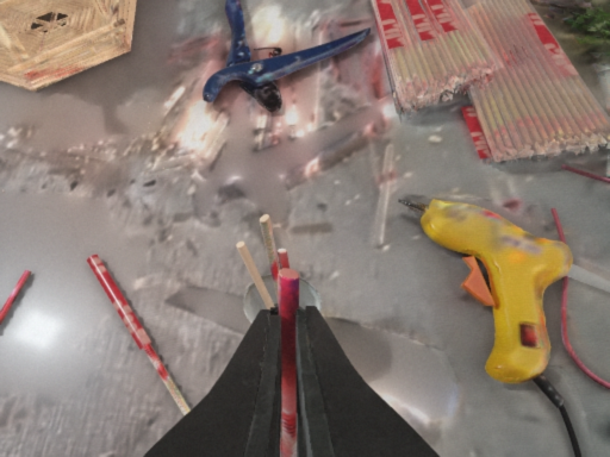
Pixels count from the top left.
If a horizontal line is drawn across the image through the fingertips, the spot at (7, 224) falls above it.
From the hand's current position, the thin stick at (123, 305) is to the left.
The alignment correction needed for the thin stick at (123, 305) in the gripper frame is 11.8 centimetres to the left and 11.6 centimetres down.
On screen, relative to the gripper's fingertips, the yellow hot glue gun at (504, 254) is higher.
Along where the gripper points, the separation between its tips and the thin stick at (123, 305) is 13.8 centimetres.
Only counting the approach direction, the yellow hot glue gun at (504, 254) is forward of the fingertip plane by 15.1 centimetres.
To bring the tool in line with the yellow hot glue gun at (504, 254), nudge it right.
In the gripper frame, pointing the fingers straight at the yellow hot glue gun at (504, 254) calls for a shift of 15.1 centimetres to the right and 8.8 centimetres down.
